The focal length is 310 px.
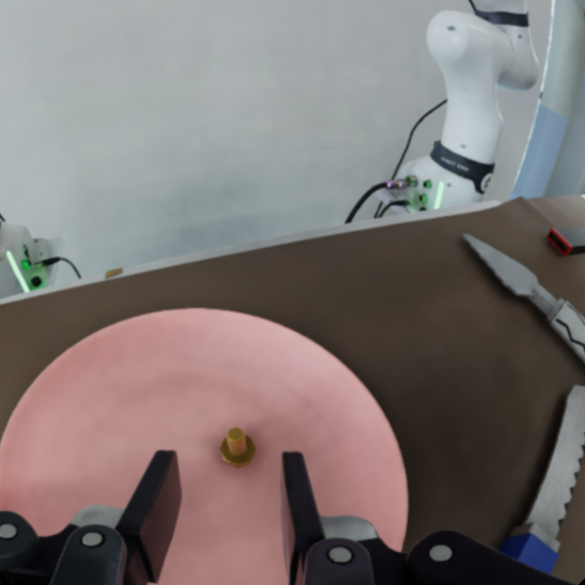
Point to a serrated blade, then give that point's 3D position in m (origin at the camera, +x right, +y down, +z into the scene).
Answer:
[582,397], at (0.228, 0.084, 0.158)

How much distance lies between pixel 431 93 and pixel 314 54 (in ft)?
1.594

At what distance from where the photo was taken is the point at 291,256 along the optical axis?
0.860ft

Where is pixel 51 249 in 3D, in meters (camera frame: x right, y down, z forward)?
(-0.403, -0.067, 0.406)

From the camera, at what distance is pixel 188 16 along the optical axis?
0.477 metres

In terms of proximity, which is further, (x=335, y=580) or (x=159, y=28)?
(x=159, y=28)

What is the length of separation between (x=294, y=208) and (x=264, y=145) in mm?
247

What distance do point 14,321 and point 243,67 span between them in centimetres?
74.2

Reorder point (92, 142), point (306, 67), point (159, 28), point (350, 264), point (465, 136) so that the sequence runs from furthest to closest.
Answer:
point (306, 67) → point (92, 142) → point (159, 28) → point (465, 136) → point (350, 264)

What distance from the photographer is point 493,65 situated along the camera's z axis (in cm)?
31.0

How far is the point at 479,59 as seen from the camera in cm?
30.5

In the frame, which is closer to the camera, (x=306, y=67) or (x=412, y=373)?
(x=412, y=373)

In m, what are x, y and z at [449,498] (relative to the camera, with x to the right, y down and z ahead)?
(0.089, 0.113, 0.130)

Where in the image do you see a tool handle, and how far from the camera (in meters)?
(569,317), 0.201 meters

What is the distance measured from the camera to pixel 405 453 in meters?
0.150

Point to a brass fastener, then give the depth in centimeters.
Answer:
(232, 449), 12.4 centimeters

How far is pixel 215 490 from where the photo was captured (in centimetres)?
12.5

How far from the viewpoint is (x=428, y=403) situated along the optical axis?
6.83 inches

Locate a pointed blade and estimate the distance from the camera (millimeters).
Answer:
(520, 282), 245 millimeters

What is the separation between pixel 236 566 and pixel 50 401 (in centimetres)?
12.8

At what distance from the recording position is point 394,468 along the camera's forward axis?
121mm
